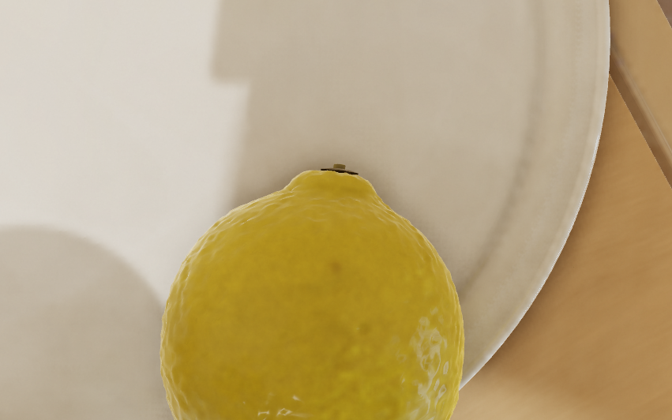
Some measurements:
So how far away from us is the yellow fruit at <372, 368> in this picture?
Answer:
It's about 10.0 centimeters away.
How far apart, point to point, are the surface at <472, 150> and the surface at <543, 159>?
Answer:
My estimate is 2.0 centimeters.
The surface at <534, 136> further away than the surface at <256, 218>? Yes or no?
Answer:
Yes.
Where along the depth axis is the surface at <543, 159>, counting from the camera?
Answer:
Looks like 16.3 centimeters.
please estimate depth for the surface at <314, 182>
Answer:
Roughly 12.1 centimeters.
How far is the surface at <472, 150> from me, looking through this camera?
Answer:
The camera is 16.6 centimeters from the surface at <472, 150>.
